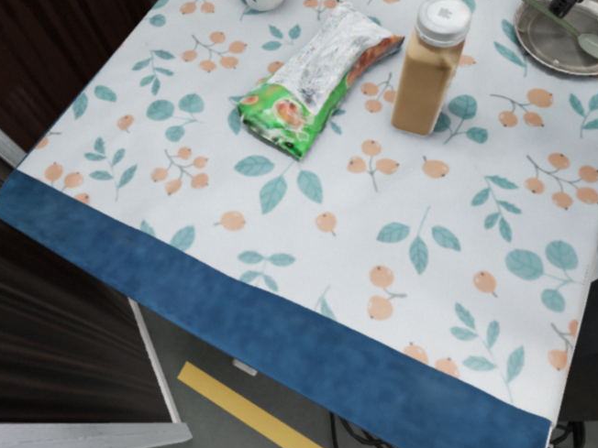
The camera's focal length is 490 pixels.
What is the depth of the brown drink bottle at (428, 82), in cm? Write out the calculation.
Actual span ≈ 4.8 cm
Edges: (400, 74), (449, 88)
Apparent span = √((449 − 400)² + (88 − 74)²) = 51 px
Distance = focal length × actual span / apparent span = 490 × 4.8 / 51 = 46.1 cm
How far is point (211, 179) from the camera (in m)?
0.532
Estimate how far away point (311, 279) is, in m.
0.475
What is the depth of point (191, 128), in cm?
56.4
